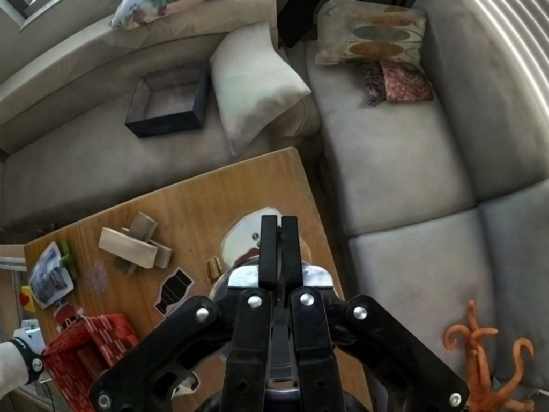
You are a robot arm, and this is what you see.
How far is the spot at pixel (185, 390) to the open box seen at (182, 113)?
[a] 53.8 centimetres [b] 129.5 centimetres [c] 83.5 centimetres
[c]
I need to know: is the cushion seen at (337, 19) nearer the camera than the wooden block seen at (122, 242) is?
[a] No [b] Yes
[a]
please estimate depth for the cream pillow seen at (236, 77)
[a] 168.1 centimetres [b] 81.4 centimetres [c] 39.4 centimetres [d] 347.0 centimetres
[b]
